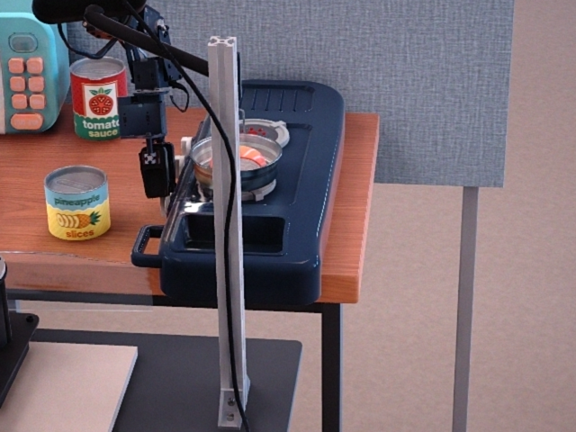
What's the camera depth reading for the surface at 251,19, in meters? 1.88 m
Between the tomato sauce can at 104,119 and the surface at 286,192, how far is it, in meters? 0.30 m
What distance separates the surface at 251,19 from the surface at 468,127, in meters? 0.30 m
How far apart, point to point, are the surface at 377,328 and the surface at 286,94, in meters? 1.03 m
